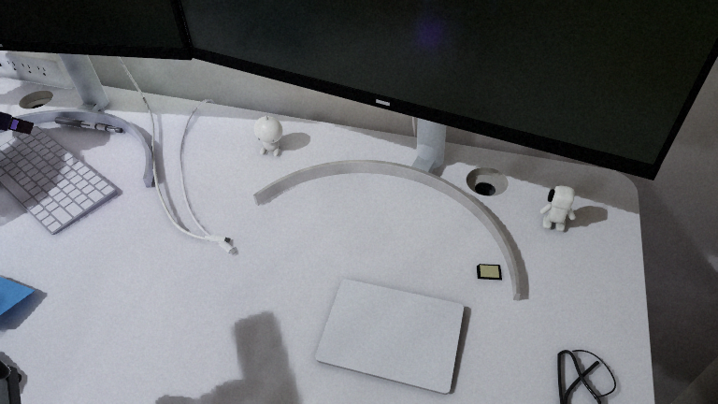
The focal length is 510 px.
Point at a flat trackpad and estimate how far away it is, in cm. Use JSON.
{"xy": [407, 333], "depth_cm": 61.3}
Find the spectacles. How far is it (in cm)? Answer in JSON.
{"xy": [595, 370], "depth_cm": 57.2}
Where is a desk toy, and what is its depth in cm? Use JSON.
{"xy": [557, 198], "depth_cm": 68.0}
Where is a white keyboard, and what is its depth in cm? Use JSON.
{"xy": [42, 161], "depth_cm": 87.0}
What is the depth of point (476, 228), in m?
0.735
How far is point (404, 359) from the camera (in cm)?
59.2
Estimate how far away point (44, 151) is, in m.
0.887
